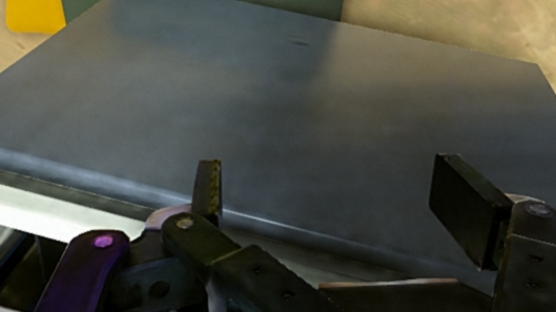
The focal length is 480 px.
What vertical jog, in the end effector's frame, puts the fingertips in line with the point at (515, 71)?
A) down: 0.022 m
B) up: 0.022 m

A)

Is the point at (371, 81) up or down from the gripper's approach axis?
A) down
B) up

A)

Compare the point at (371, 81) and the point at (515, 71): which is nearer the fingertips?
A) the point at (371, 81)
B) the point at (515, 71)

A)

